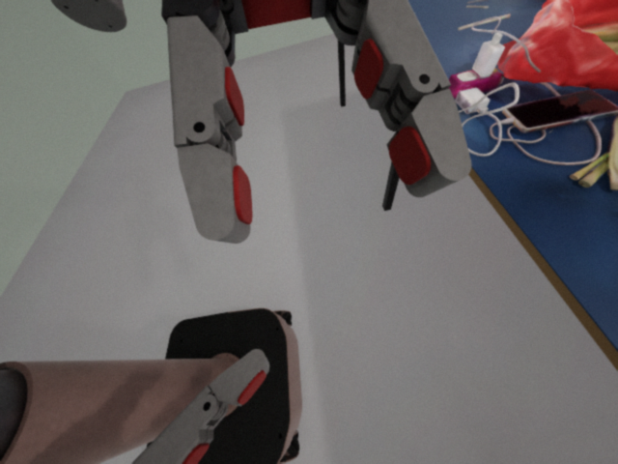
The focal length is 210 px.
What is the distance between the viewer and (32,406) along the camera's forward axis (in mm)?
263

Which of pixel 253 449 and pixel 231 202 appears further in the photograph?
pixel 253 449

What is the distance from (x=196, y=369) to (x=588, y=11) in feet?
4.24

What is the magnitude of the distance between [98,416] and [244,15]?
0.54m

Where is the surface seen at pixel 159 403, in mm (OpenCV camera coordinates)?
(-300, 345, 428)

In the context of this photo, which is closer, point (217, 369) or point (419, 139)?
point (419, 139)

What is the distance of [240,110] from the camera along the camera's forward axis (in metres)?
0.14

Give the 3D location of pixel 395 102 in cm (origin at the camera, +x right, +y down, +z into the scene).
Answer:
(5.5, -8.2, 13.6)

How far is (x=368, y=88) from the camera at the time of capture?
14.0 cm

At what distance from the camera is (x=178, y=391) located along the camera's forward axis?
0.48 m

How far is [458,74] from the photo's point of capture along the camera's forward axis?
505mm

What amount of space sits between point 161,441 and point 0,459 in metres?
0.26

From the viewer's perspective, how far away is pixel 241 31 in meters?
0.15

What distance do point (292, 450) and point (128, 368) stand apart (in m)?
0.66

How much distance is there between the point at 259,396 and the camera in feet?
2.38

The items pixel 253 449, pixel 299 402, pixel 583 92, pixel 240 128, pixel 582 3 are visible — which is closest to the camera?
pixel 240 128

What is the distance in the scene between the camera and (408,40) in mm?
118
